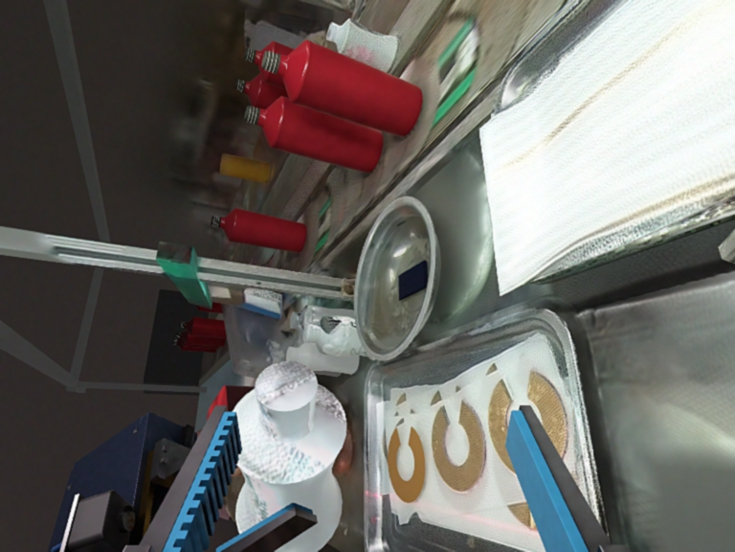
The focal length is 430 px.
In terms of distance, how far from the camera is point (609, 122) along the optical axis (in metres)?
0.29

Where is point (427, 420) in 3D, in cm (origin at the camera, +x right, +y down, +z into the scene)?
(6.8, 16.3, 48.5)

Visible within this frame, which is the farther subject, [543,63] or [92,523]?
[543,63]

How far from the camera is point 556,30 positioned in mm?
336

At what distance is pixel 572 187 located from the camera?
0.31 m

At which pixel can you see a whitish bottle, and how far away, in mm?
(335,334), 588 mm

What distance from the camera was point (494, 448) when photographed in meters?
0.39

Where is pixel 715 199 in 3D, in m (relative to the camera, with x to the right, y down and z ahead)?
(0.175, -0.038, 0.216)

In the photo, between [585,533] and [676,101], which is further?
[676,101]

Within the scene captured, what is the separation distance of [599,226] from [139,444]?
1.085ft

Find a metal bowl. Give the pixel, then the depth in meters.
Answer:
(396, 252), 0.604 meters

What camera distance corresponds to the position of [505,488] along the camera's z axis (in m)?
0.37

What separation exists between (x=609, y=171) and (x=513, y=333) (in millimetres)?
154

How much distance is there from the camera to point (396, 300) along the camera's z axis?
0.59 m

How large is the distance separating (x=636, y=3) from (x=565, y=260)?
6.95 inches

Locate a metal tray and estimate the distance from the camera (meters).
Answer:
(512, 327), 0.369 meters

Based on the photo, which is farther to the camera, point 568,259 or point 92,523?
point 568,259

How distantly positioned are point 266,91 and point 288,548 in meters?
0.90

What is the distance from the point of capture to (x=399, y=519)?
0.51 meters

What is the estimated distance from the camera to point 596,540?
9.7cm
